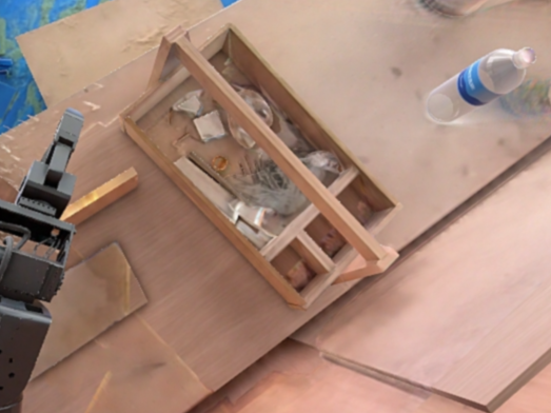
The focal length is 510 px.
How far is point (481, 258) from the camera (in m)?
0.800
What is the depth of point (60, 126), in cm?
65.2
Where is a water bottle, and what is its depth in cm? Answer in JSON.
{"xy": [511, 66], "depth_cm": 87.5}
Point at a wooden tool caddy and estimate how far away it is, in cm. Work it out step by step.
Location: (333, 219)
Edges: (157, 54), (366, 276)
Size in pixels = √((366 - 157)² + (276 - 54)²) = 305 px
Actual size ≈ 50.3 cm
Depth = focal length · actual size / size in pixels = 510 · 50.3 / 305 = 84.1 cm
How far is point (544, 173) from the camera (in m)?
1.008
